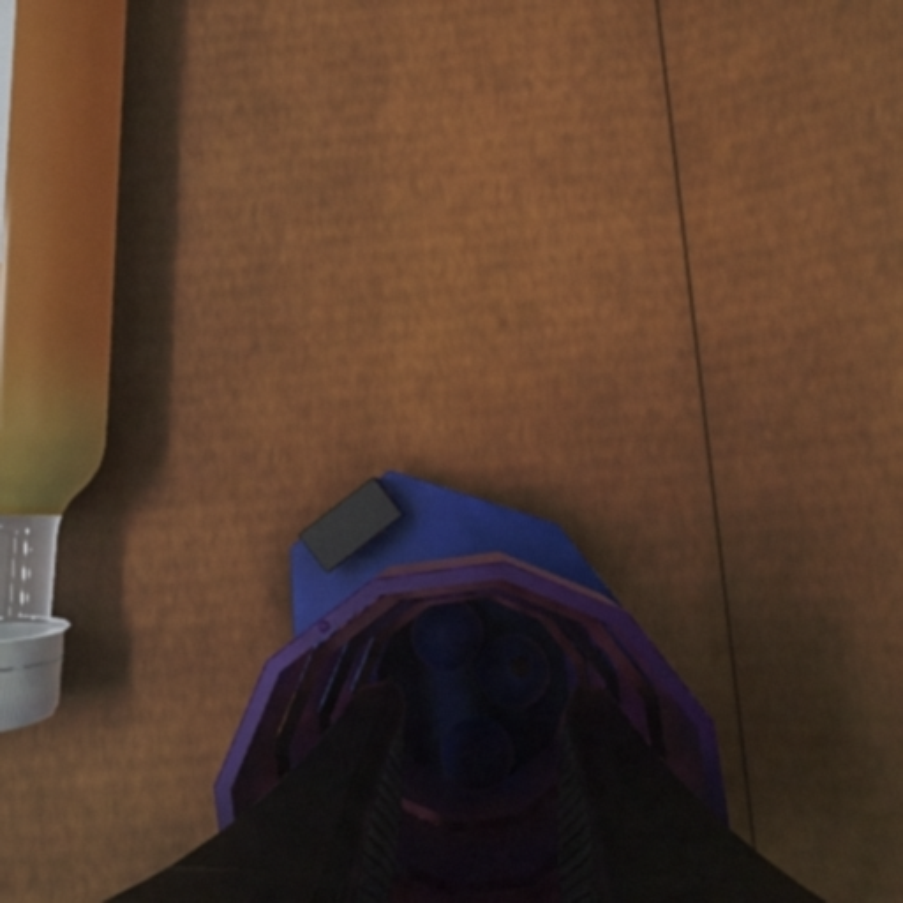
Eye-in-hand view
For the fingers to point straight at the spot at pixel [355, 101], how much horizontal and vertical travel is needed?
1: left by 0.033 m and down by 0.101 m
2: right by 0.033 m and up by 0.101 m
3: left by 0.033 m and up by 0.101 m
4: right by 0.033 m and down by 0.101 m
=> 3
Relative to the gripper's current aim, how far over and up or down is the spot at pixel [817, 856]?
1: left by 0.073 m and up by 0.062 m
2: right by 0.073 m and up by 0.062 m
3: right by 0.073 m and down by 0.062 m
4: left by 0.073 m and down by 0.062 m
=> 3
In this image, is the spot at pixel [37, 863] less than 0.056 m from the tips of the fingers?
1: Yes
2: No
=> 2
tcp to the spot at pixel [817, 856] along the approach axis, how far
1: 0.113 m
2: 0.052 m
3: 0.024 m
=> 2
